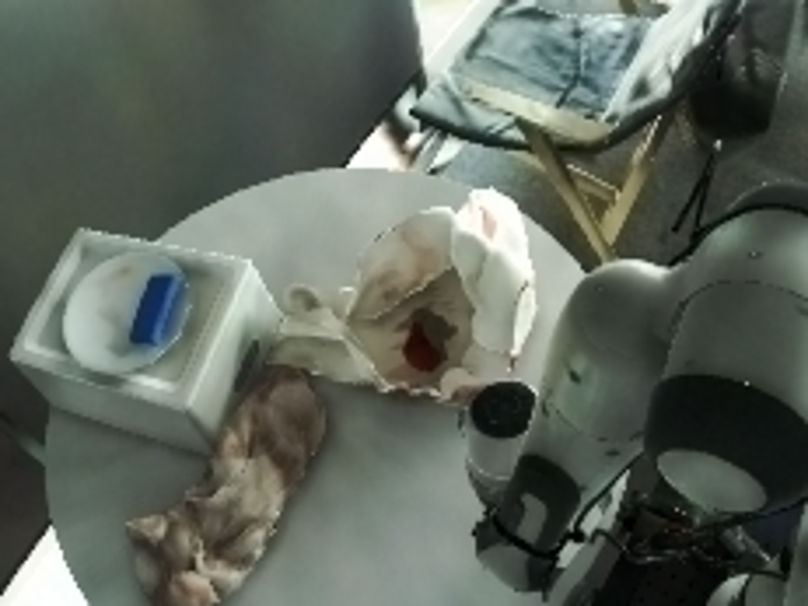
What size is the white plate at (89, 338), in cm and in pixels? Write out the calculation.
Physical size ≈ 22.1 cm
Edge pixels: (78, 360), (174, 264)
Size in pixels = √((174 - 78)² + (360 - 264)²) = 136 px
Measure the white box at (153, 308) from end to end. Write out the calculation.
Physical size ≈ 32.0 cm
Edge pixels: (114, 426), (175, 245)
Size in pixels = √((175 - 114)² + (426 - 245)²) = 191 px
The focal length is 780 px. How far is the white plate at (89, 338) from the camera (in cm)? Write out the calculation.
Distance = focal length × physical size / size in pixels = 780 × 22.1 / 136 = 126.8 cm
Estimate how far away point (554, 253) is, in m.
1.360
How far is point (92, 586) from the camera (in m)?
1.136
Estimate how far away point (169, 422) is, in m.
1.176
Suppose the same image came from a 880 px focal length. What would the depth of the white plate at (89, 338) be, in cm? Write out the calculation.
Distance = focal length × physical size / size in pixels = 880 × 22.1 / 136 = 143.0 cm
